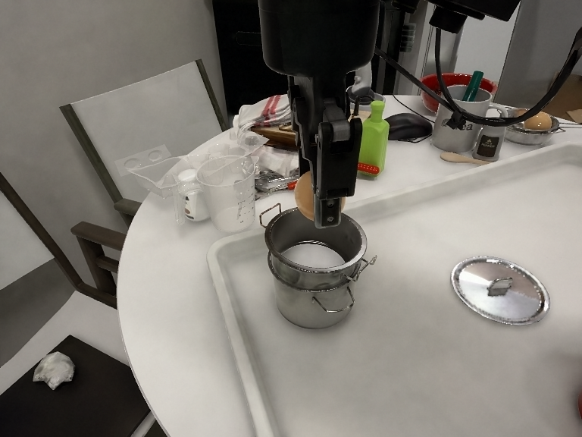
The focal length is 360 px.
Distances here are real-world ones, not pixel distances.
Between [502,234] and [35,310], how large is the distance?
1.196 meters

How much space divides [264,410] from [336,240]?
0.185m

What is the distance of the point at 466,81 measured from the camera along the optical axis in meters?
0.832

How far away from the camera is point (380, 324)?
0.379 metres

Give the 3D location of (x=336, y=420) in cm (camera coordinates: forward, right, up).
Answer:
(30.6, 4.0, -17.4)

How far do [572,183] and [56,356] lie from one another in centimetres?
98.9

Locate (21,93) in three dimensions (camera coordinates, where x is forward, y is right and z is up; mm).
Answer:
(857, -650, 301)

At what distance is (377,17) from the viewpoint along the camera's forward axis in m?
0.219

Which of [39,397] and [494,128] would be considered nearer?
[494,128]

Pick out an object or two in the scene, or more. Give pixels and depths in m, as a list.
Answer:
- clear measuring jug [220, 196]: 0.464 m
- steel pot [312, 309]: 0.352 m
- white red striped towel [277, 108]: 0.660 m
- pot lid [494, 287]: 0.404 m
- metal pot [333, 246]: 0.404 m

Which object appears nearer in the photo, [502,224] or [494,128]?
[502,224]

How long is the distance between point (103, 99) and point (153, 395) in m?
0.829

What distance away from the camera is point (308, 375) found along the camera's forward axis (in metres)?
0.338

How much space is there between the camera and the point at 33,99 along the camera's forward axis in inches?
34.76

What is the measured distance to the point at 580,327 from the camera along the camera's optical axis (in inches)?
14.35

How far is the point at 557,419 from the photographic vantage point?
11.76 inches

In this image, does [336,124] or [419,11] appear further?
[419,11]

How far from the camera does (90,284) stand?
46.27 inches
